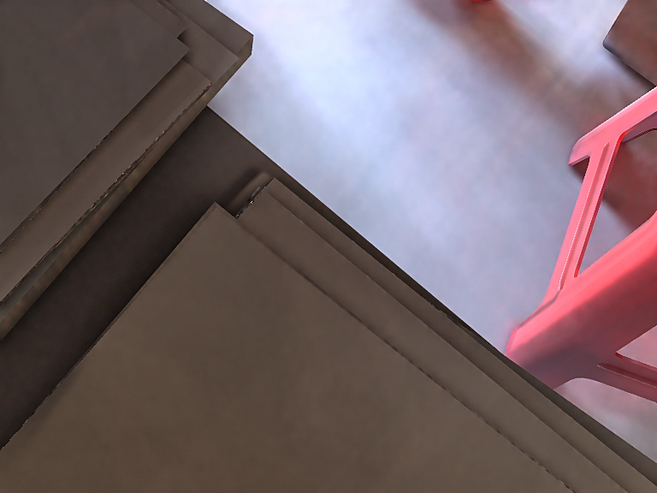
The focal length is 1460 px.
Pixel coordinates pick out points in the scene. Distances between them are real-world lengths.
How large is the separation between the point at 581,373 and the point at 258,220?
2.575 ft

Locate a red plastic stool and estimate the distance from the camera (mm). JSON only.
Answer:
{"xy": [570, 325], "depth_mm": 1673}

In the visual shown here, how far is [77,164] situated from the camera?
1.043 metres

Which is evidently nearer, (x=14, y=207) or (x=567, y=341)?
(x=14, y=207)

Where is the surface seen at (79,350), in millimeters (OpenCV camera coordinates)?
(-177, 74, 1041)

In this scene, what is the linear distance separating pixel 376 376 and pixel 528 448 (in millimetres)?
118

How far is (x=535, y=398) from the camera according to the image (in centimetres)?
104.8

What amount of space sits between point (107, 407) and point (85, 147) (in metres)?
0.188

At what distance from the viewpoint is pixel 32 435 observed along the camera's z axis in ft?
3.261

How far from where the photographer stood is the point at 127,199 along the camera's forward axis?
108.3 centimetres

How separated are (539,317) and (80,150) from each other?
85.4 cm

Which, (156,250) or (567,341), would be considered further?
(567,341)

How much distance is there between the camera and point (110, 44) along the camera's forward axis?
107.7cm

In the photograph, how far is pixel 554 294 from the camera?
5.726 feet

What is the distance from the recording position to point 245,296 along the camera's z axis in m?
1.043

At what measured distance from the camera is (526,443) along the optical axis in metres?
1.032

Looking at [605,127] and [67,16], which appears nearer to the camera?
[67,16]

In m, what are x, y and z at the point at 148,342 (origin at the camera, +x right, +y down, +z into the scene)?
(-0.126, 0.067, 1.024)
